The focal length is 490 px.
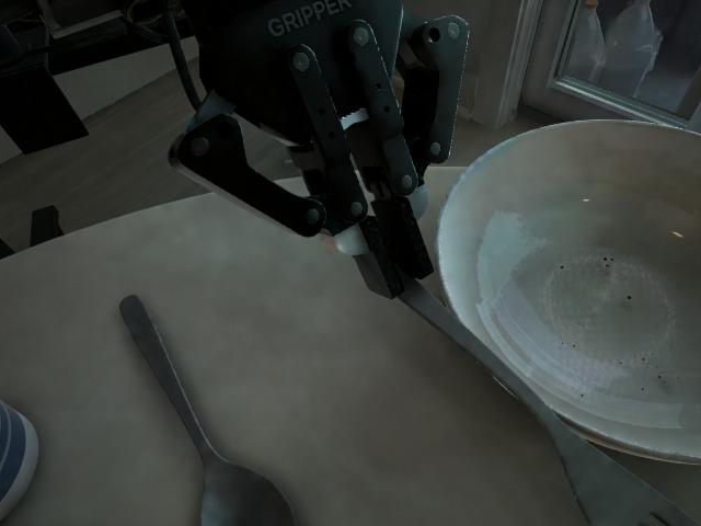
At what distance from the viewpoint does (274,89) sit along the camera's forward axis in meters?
0.171

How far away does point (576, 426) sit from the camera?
0.587 feet

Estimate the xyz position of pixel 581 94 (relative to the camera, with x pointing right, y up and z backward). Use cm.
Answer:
(61.4, 44.9, -131.9)

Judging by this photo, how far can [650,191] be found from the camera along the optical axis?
27.6cm

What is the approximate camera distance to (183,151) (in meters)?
0.157

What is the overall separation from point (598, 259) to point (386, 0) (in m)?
0.179

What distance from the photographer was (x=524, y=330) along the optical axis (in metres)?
0.249

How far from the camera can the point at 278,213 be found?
0.577ft

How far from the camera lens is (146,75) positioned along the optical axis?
1.796 meters

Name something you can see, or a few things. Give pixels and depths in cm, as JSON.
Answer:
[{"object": "grey fork", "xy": [634, 501], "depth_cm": 16.6}, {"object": "grey spoon", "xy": [251, 506], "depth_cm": 21.9}]

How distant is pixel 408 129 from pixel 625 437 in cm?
15.7

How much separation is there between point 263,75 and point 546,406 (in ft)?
0.507

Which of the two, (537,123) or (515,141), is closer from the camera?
(515,141)

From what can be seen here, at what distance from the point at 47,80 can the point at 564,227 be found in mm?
465

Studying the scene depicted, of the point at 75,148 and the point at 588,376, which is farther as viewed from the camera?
the point at 75,148

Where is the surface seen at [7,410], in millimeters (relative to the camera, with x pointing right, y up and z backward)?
(-167, -71, -231)

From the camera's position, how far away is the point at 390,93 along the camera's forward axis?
185 millimetres

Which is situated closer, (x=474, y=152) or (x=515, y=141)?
(x=515, y=141)
